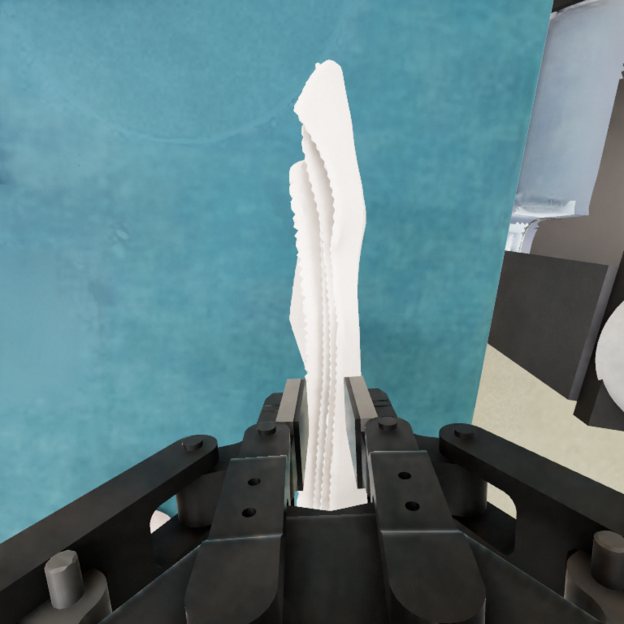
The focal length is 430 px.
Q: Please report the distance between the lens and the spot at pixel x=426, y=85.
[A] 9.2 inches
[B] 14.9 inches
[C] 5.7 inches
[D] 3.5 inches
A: B
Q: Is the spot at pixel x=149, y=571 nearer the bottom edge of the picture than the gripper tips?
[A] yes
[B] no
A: A
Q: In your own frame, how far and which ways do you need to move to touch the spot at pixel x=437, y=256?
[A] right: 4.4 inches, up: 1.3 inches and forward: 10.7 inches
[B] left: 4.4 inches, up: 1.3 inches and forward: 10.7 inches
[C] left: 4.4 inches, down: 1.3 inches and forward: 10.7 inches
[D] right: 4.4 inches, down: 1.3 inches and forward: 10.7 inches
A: A
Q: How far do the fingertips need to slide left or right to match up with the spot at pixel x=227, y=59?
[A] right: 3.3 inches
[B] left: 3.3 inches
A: B
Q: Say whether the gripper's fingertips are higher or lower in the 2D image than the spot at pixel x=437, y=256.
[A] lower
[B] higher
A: A
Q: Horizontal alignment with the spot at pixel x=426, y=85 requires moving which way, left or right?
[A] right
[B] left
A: A
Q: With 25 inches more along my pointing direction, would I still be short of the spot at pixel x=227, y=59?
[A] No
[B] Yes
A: A
